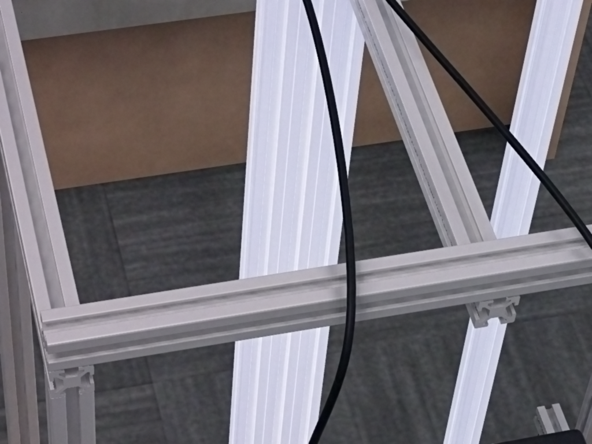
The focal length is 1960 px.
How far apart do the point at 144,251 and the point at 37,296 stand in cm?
91.5

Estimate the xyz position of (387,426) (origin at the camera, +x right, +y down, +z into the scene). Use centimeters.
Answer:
(7.9, 17.7, 169.9)

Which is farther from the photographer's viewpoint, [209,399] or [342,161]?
[209,399]

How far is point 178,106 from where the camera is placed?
1.80m

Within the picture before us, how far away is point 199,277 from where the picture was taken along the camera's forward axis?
179.3 cm

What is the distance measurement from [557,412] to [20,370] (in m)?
0.53

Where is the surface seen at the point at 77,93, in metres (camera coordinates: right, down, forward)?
(-0.196, -0.115, 1.759)

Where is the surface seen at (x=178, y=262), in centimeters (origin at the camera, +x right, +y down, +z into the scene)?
(-10.8, 3.7, 180.2)

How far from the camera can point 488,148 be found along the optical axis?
191.8 cm

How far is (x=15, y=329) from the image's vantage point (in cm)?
125.0

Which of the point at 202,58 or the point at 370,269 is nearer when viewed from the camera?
the point at 370,269

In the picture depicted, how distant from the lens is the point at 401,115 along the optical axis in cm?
100.3

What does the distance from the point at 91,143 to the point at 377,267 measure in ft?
3.13

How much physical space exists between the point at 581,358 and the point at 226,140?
390mm

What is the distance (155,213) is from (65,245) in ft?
3.04

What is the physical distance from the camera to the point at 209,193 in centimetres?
185.8

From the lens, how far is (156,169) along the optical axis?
186.3 cm

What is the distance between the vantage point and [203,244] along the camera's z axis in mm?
1818

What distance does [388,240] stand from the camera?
1.83 meters

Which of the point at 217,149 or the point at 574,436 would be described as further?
the point at 217,149

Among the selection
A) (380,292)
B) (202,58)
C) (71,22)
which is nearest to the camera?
(380,292)

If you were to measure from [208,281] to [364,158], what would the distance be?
21.6 cm

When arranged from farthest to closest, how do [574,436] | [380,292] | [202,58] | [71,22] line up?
1. [202,58]
2. [71,22]
3. [574,436]
4. [380,292]
